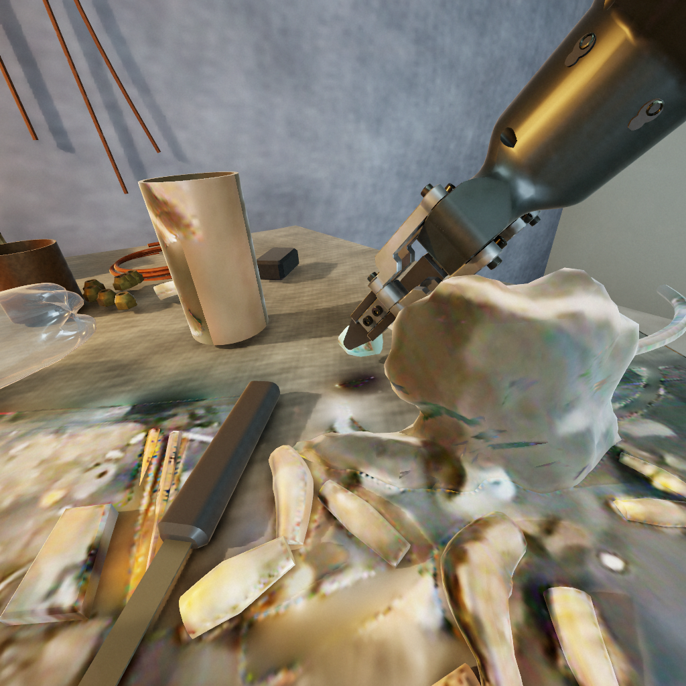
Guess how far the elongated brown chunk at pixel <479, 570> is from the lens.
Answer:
110mm
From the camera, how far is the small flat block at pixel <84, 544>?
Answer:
130mm
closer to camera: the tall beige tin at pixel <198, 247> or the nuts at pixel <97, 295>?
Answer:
The tall beige tin
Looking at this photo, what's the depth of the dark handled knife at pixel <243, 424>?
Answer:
178mm
